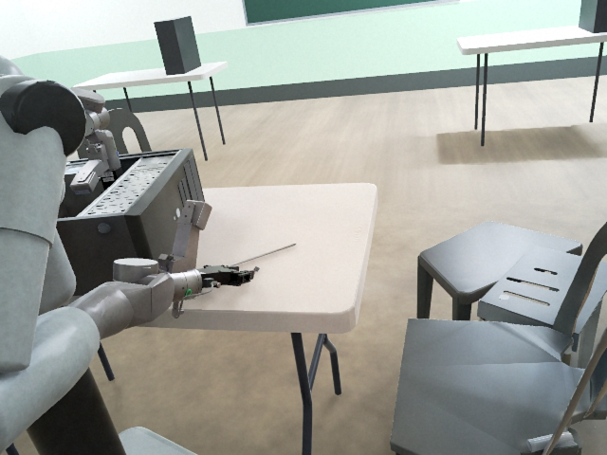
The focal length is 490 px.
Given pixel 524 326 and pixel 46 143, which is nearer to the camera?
pixel 46 143

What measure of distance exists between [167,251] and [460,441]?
2.312ft

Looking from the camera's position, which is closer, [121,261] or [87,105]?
[121,261]

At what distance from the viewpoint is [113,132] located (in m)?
2.422

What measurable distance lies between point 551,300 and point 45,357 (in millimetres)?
1214

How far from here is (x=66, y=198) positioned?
1285 millimetres

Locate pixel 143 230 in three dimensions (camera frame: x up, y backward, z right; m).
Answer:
(-0.006, -0.946, -0.309)

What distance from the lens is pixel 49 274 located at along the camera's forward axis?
736mm

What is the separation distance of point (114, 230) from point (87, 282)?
0.144 metres

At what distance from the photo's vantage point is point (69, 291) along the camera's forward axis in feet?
2.528

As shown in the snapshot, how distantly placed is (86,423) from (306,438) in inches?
22.00

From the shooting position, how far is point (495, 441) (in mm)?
939

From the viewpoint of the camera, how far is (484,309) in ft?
4.363

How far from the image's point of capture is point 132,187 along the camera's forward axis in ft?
3.633

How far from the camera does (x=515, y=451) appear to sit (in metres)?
0.914

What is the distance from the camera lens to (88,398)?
862mm

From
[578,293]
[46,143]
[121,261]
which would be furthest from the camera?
[578,293]

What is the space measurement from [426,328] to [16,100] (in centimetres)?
104.7

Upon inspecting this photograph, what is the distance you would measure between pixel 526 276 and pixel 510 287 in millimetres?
77

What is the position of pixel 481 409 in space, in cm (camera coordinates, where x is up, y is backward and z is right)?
(-37.4, -100.7, 36.6)

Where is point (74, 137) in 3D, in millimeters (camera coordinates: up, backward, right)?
(98, -537, -251)

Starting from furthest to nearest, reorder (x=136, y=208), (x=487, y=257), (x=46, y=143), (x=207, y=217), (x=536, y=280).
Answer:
(x=487, y=257), (x=536, y=280), (x=136, y=208), (x=207, y=217), (x=46, y=143)
